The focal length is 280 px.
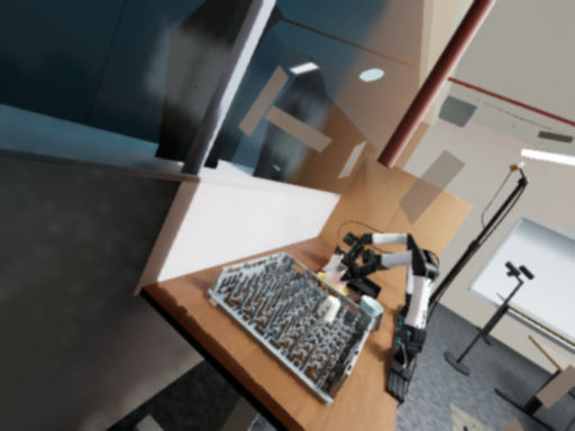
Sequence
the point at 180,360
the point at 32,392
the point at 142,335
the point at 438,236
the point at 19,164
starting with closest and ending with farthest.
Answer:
the point at 19,164 → the point at 32,392 → the point at 142,335 → the point at 180,360 → the point at 438,236

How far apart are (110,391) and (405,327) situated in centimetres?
110.5

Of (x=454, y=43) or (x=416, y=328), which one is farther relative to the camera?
(x=416, y=328)

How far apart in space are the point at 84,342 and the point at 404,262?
116.7 centimetres

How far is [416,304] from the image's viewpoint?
1.11 m

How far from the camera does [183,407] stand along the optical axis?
134.6 centimetres

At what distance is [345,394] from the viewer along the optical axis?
831 millimetres

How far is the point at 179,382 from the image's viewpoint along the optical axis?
1451 millimetres

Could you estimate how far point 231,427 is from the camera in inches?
38.66

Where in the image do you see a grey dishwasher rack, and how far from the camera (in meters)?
[221, 282], 0.981 meters

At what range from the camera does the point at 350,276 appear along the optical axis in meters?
1.43

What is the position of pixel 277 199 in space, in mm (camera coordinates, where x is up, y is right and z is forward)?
(74, -43, 1286)

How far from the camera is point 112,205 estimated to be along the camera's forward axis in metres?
0.61

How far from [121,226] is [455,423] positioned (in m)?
2.87

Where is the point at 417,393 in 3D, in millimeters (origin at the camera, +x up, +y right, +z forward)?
(-1499, 1092, 2383)

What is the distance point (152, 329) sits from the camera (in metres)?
1.00

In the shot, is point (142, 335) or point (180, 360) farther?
point (180, 360)

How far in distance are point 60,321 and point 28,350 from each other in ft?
0.25
